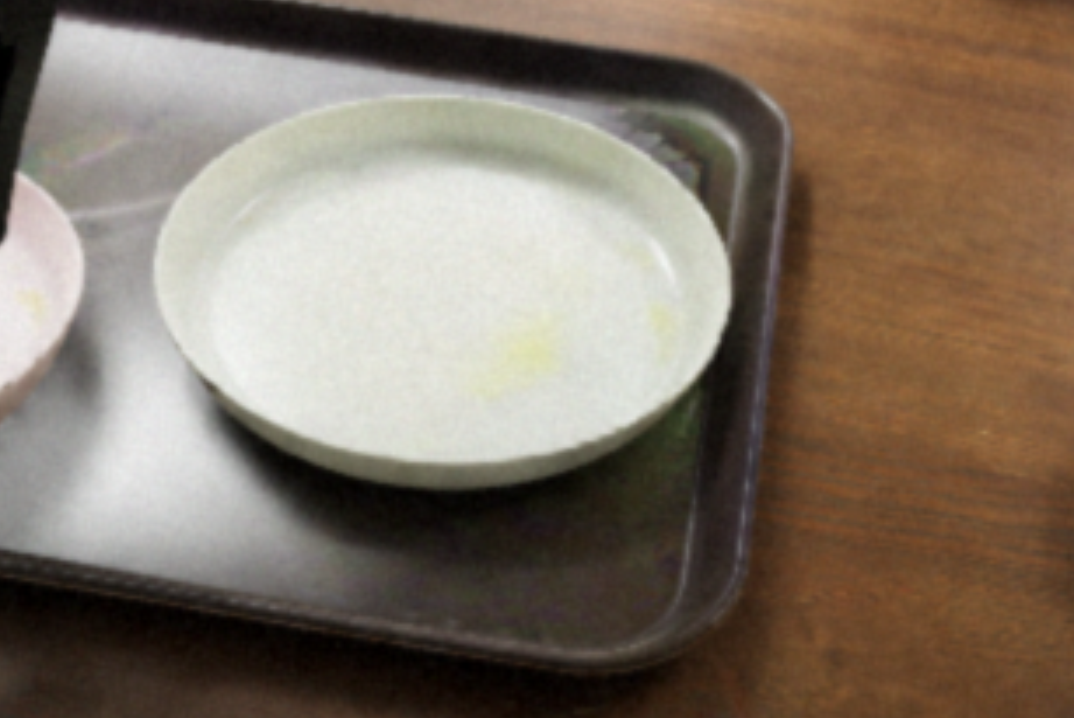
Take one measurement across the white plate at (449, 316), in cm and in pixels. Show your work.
Physical size: about 18.4 cm
Edge pixels: (158, 292), (731, 292)
Size in pixels = 731 - 158 = 573 px
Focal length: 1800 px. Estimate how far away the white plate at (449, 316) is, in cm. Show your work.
Distance = focal length * physical size / size in pixels = 1800 * 18.4 / 573 = 57.8 cm
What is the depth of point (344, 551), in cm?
51.5
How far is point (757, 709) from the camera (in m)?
0.489
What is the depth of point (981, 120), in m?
0.709
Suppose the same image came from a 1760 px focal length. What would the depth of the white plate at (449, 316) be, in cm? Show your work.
Distance = focal length * physical size / size in pixels = 1760 * 18.4 / 573 = 56.5 cm
